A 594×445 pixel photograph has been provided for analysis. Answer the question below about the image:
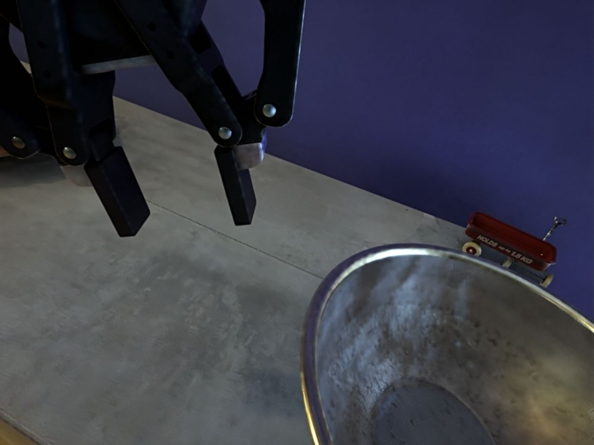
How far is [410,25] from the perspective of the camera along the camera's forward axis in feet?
1.414

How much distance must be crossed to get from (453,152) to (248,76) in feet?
1.082

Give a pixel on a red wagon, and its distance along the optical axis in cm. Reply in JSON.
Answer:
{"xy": [539, 259], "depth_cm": 38.8}

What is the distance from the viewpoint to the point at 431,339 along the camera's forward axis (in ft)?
0.813

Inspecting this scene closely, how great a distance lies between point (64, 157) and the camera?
0.135m

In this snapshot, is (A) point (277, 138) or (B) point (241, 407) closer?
(B) point (241, 407)

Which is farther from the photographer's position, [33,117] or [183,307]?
[183,307]

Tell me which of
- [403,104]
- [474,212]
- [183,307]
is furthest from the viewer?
[403,104]

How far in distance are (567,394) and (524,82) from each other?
363 millimetres

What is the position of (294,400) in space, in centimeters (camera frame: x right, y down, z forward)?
(-0.2, 12.7, 24.3)

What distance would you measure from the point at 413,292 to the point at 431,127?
316 mm

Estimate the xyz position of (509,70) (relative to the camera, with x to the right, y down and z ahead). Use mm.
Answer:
(259, -186, 417)

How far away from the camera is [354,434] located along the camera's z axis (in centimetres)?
19.3

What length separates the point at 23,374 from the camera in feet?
0.727

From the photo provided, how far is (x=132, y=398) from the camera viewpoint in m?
0.223

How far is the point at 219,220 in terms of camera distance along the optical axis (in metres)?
0.394

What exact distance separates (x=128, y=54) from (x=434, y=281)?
225mm

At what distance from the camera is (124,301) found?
0.282m
